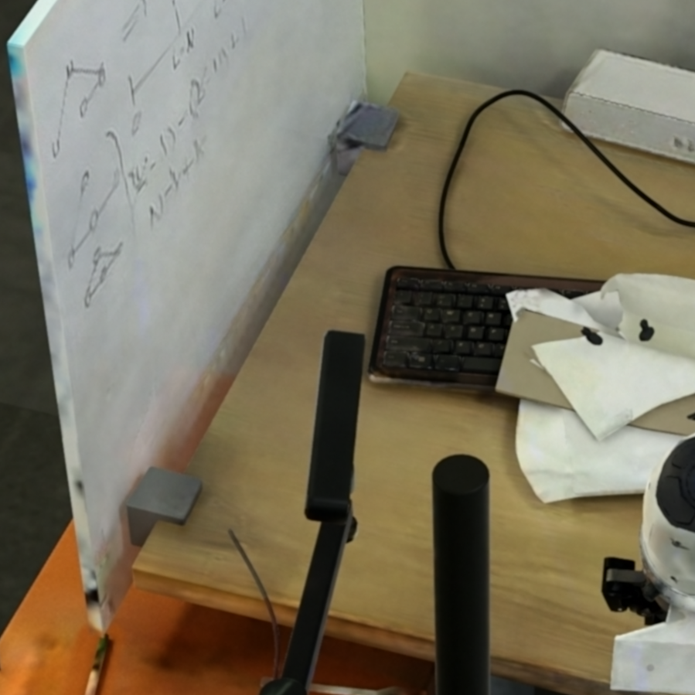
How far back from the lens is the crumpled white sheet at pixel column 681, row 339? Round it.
I'd estimate 2.5m.
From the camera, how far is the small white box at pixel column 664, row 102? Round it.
The small white box at pixel column 664, row 102 sits about 2.8m away.
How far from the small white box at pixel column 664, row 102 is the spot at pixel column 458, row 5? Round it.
Close to 0.3m.
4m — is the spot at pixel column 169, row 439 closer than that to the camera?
Yep
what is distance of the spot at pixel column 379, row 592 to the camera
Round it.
Looks like 2.4m.
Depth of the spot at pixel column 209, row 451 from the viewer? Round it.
2.5m.
